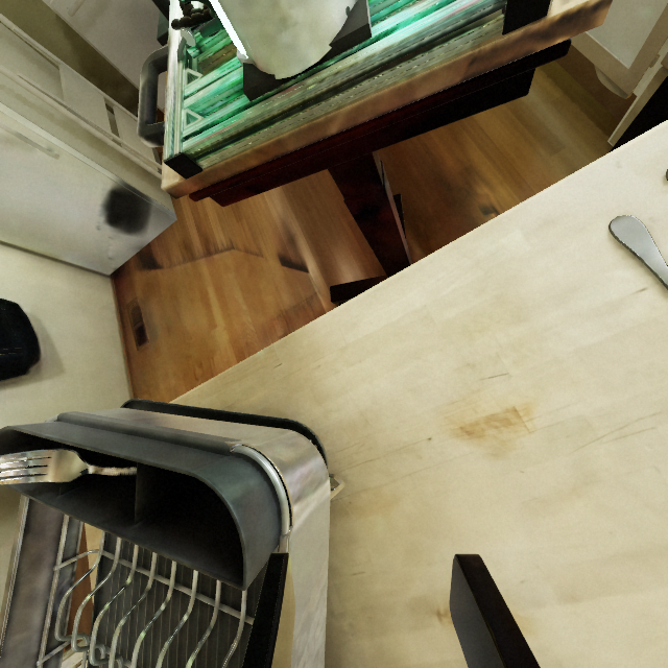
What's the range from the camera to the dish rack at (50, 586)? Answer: 310 millimeters
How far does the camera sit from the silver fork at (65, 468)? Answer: 230 millimeters
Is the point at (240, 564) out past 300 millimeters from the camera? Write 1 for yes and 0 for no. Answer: 0
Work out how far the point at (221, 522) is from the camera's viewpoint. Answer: 195 millimeters
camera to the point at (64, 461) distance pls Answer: 230 millimeters
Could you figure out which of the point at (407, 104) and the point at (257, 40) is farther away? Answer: the point at (407, 104)
